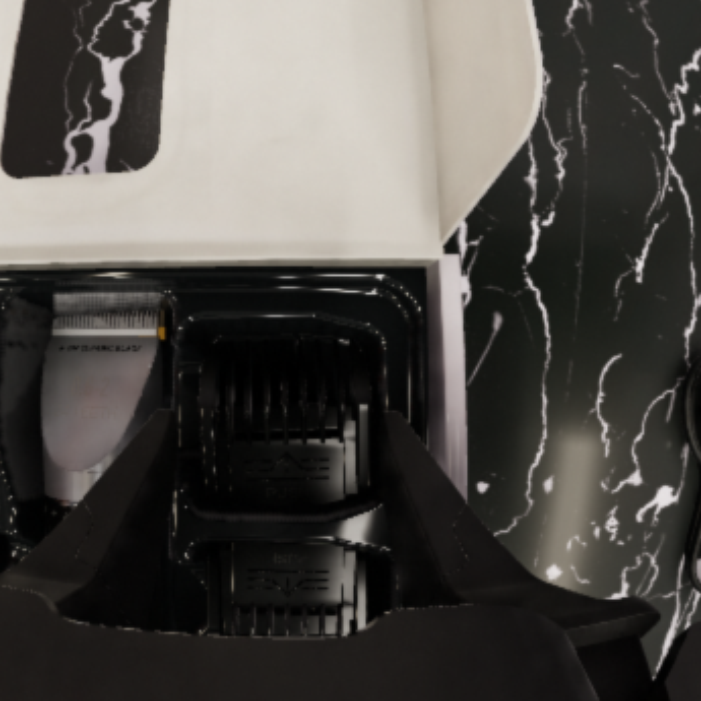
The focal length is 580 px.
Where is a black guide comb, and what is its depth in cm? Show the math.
Pixel: (263, 466)
Opposite edges: (199, 421), (371, 421)
Apparent size = 371 - 199 = 172 px
Real size ≈ 4.7 cm
Depth = focal length * real size / apparent size = 580 * 4.7 / 172 = 15.8 cm
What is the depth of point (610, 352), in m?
0.20
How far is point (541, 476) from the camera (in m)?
0.20
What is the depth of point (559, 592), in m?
0.08
